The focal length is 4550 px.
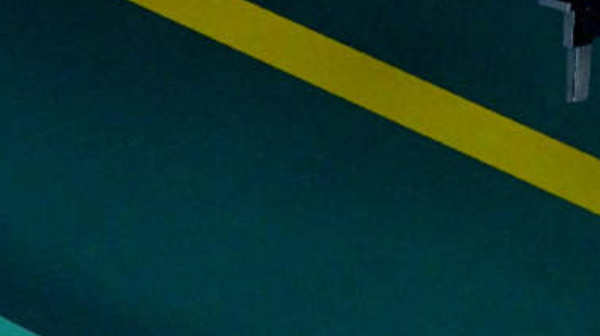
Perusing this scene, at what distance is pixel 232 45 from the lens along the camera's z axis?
4.383m

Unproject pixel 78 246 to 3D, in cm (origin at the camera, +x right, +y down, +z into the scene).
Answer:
(-20.4, 7.2, 420.3)

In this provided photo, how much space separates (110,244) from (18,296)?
0.103 meters

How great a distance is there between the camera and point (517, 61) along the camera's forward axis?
433.4 centimetres

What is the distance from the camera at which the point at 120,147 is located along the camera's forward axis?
4.293 metres

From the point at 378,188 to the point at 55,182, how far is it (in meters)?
0.306

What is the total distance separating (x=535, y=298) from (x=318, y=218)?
0.752ft

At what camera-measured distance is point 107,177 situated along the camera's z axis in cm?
426.5

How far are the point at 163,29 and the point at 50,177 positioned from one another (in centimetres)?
22.3

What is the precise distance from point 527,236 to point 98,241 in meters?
0.397

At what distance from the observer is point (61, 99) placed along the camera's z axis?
4348 millimetres

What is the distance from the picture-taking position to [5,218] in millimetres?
4236

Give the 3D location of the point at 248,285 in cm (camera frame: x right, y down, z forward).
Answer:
(-4.7, 10.8, 414.7)

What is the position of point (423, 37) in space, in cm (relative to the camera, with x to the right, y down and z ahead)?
(11.9, -12.6, 436.9)

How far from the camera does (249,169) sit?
4.257m

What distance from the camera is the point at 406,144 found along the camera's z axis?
4265 mm

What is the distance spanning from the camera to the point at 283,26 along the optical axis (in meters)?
4.396
